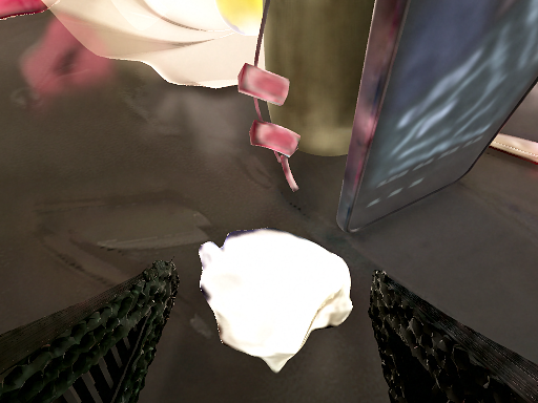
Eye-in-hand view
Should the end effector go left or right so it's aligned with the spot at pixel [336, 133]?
Right
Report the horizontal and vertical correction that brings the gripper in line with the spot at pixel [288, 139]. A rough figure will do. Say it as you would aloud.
One centimetre right, then five centimetres up
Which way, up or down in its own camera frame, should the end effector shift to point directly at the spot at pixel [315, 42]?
Up
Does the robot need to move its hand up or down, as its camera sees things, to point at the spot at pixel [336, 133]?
Up
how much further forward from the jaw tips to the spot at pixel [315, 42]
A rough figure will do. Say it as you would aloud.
Three centimetres
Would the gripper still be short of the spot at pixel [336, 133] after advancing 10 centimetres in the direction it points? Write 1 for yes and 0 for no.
0
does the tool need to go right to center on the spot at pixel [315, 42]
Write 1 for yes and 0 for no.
1
